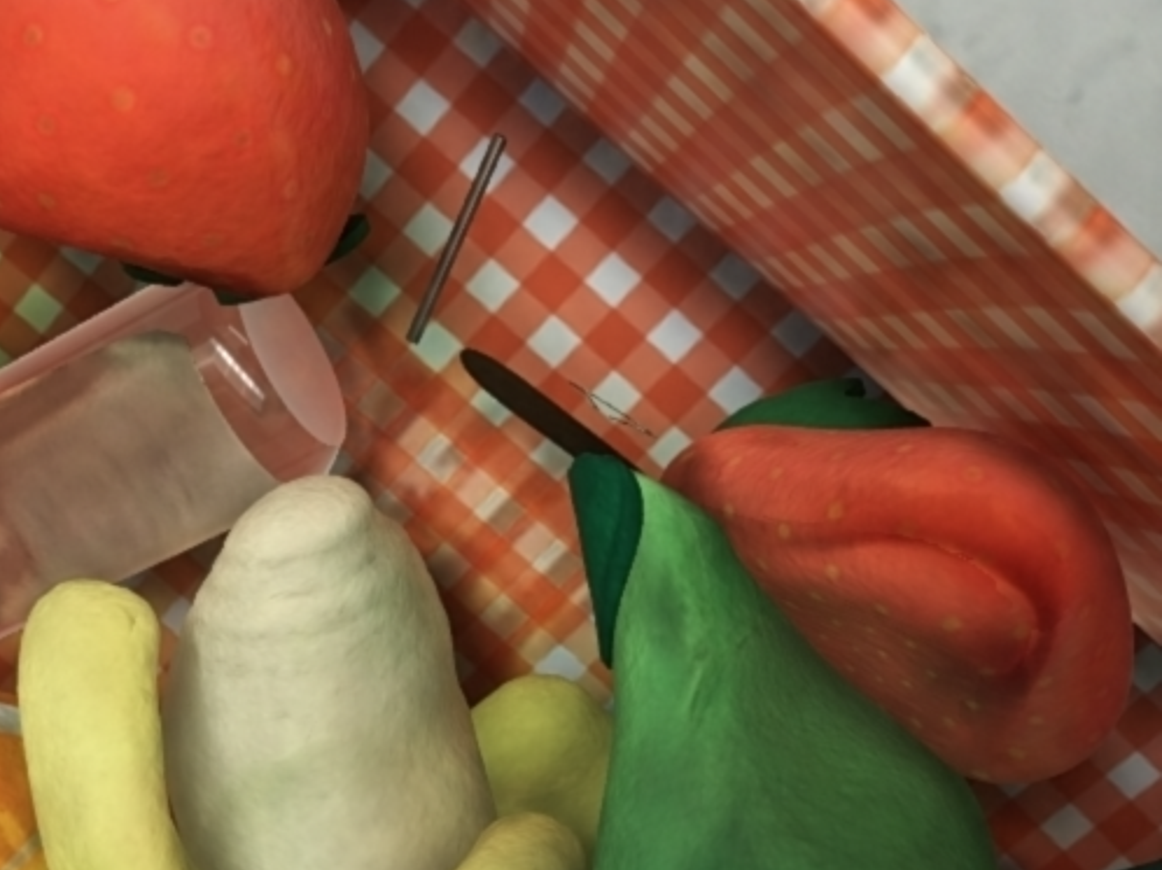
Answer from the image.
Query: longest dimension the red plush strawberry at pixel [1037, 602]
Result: 5.2 cm.
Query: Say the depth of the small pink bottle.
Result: 18.9 cm.
